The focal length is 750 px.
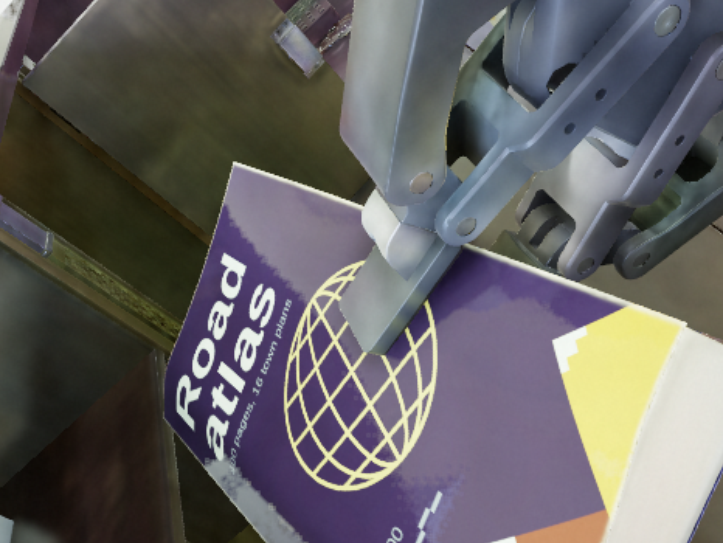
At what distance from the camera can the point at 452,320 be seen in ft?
0.58

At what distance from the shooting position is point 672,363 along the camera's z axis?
0.13 m

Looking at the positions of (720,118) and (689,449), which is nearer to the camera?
(689,449)

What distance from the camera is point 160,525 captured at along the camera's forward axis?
0.28 meters

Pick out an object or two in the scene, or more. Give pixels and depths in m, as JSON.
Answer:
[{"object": "book", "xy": [413, 532], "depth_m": 0.171}]

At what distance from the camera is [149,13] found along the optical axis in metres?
0.48

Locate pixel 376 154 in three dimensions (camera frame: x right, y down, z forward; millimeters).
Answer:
(3, -24, 154)

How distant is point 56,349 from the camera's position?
0.35 metres

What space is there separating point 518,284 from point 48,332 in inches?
9.82

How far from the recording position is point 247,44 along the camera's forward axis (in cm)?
51.4

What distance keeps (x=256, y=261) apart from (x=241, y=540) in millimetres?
254

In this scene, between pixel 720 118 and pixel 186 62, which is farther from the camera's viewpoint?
pixel 186 62

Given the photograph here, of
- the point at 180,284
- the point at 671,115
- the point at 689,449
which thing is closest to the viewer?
the point at 689,449

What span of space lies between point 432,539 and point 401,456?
21mm

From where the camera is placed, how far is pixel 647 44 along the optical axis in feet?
0.49

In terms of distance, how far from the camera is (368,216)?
0.586ft

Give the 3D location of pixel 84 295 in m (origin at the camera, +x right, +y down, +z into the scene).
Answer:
(-0.126, 0.011, 0.343)

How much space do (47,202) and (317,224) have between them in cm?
35.7
